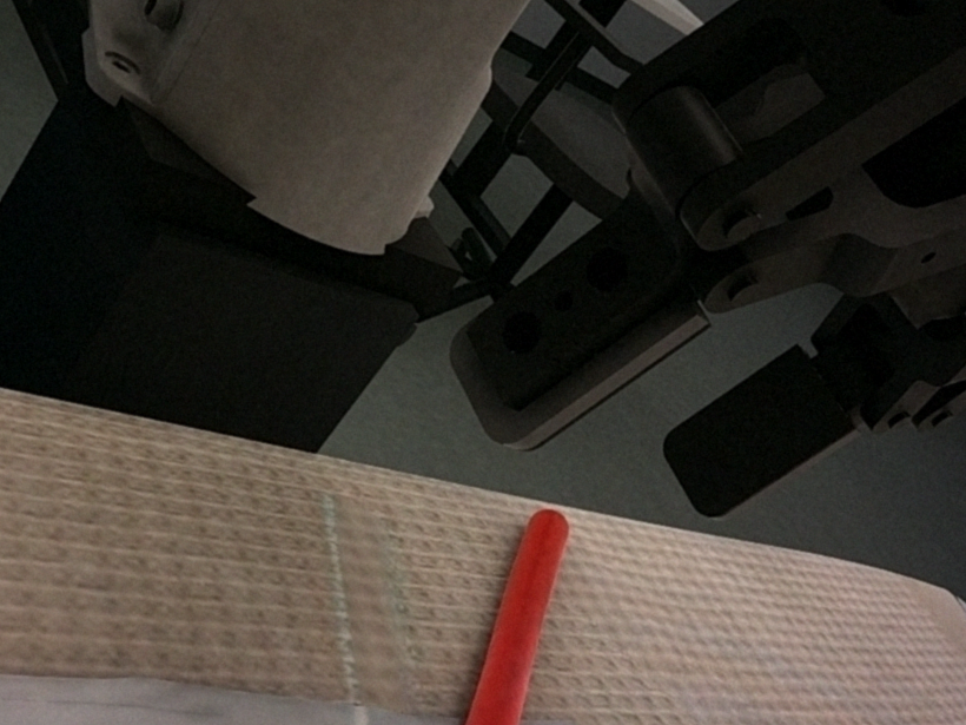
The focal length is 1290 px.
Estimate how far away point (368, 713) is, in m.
0.355
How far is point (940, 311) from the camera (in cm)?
23.0
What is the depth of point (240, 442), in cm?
42.7
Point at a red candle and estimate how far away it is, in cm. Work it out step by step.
Pixel: (535, 585)
Opposite edges: (490, 644), (533, 658)
Size in the image = √((533 - 490)² + (658 - 644)²) = 45 px
Physical size ≈ 1.4 cm
Distance from the camera = focal length · physical size / size in the image = 1290 · 1.4 / 45 = 40.1 cm
